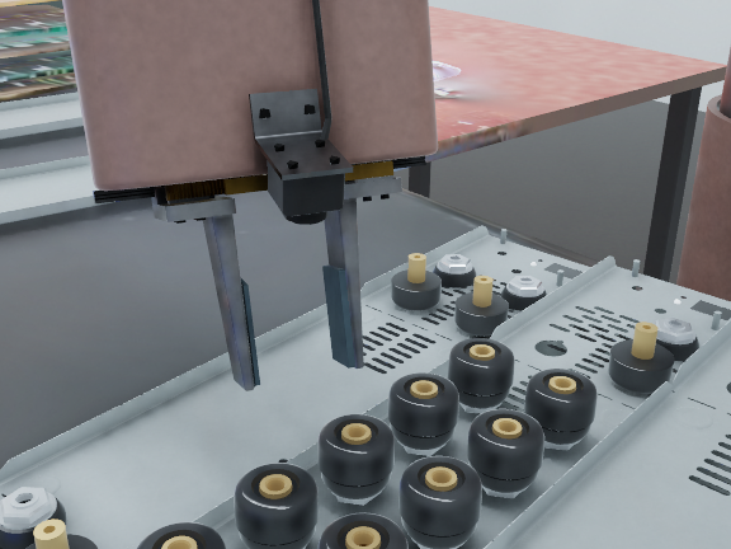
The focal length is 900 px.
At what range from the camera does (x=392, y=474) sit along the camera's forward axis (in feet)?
1.29

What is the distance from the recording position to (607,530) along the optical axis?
32.5cm

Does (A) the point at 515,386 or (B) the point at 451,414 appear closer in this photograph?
(B) the point at 451,414

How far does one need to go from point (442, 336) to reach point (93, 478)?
21.7 cm

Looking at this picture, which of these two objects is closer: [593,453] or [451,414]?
[593,453]

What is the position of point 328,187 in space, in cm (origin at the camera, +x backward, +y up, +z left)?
(-32.9, 3.2, 1.4)

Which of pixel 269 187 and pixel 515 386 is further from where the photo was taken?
pixel 515 386

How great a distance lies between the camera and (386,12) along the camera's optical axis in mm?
361

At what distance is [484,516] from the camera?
1.213ft

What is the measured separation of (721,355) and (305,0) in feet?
0.86

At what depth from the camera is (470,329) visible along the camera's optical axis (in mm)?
530

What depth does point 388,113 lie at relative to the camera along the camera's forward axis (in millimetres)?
367

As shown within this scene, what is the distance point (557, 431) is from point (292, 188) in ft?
0.55

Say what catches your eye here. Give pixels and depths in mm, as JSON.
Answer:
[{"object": "black cylinder", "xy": [424, 413], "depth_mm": 386}]

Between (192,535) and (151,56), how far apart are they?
0.17 m

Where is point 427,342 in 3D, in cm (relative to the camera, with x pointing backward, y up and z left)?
(-52.7, -4.0, -3.6)

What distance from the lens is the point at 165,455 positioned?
0.43 meters

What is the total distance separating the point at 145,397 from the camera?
46.0cm
